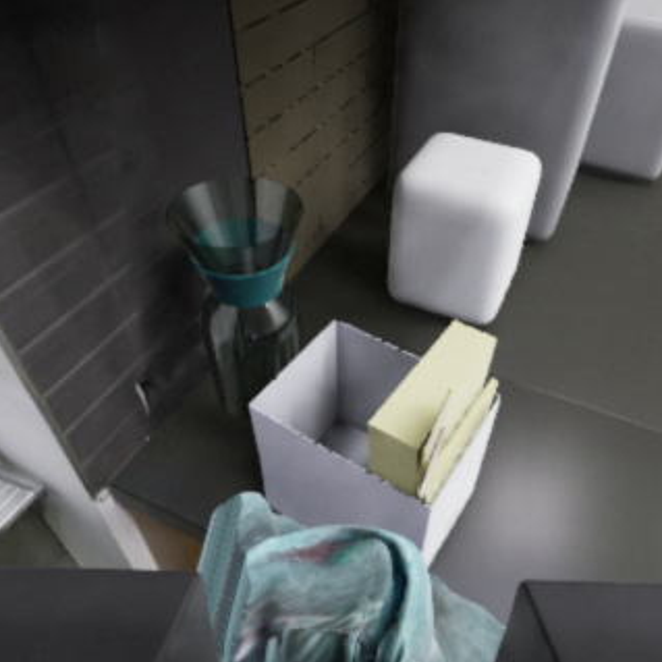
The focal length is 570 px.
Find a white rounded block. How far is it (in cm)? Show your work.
Position in the image: (480, 241)
Edge pixels: (433, 311), (478, 139)
Size in the image = sqrt((478 - 433)**2 + (311 - 139)**2) = 178 px
Physical size ~ 21.6 cm
Depth = focal length * physical size / size in the image = 570 * 21.6 / 178 = 69.2 cm
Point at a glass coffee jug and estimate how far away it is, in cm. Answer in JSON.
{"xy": [260, 339], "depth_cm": 53.7}
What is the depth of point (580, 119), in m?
0.73
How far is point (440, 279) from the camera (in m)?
0.70
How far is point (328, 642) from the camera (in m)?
0.13
